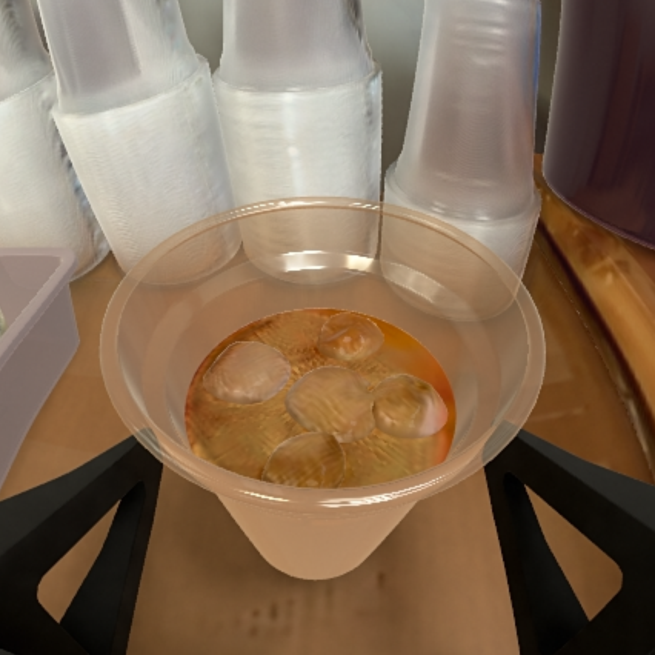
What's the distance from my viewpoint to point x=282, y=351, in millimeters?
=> 117 mm
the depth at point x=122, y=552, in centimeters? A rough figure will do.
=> 9 cm
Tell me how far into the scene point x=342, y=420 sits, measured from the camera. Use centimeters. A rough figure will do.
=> 10 cm
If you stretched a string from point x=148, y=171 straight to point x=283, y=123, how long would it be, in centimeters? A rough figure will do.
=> 7 cm
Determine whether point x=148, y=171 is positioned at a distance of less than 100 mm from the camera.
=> nope
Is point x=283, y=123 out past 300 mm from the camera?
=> nope
